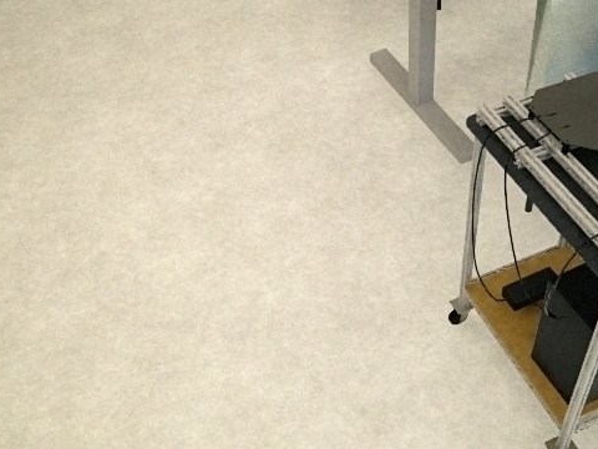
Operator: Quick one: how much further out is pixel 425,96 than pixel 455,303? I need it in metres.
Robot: 0.59 m
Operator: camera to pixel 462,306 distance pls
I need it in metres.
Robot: 1.97 m
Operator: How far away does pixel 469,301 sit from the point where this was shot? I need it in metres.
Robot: 1.97 m
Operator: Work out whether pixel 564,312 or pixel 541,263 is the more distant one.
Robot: pixel 541,263
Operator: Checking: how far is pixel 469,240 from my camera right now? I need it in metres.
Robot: 1.77 m
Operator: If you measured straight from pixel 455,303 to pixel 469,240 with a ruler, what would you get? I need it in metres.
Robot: 0.28 m
